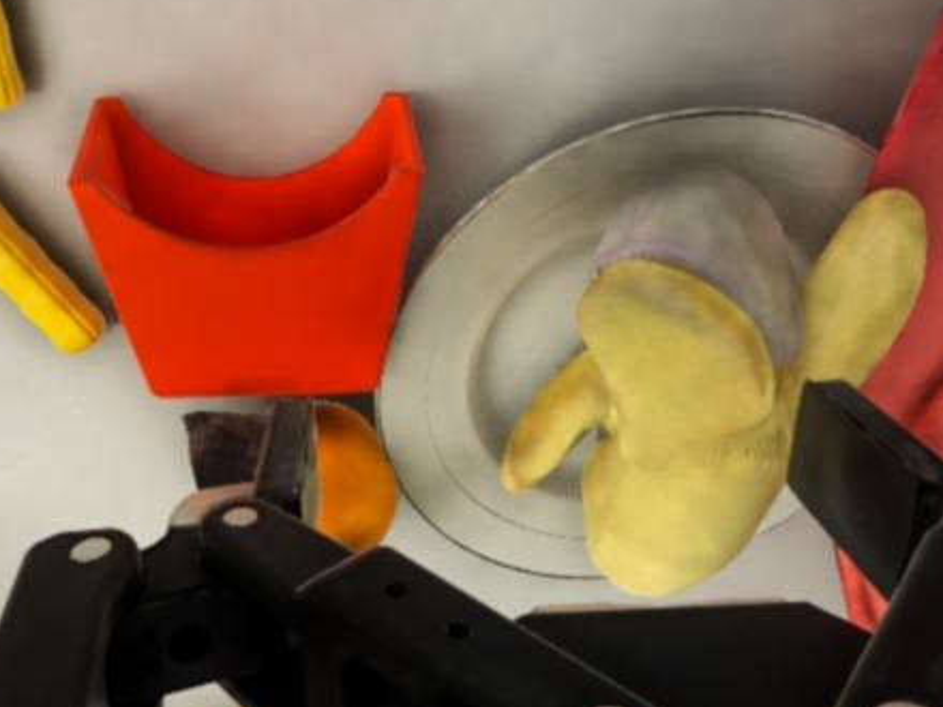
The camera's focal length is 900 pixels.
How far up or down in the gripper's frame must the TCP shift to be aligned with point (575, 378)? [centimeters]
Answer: Down by 1.9 cm
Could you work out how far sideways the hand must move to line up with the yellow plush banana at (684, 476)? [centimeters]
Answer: Right by 4.3 cm
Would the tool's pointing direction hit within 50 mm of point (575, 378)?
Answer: Yes
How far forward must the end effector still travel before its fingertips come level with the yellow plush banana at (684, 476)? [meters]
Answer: ~0.031 m
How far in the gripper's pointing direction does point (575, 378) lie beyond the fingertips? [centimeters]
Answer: ~5.9 cm
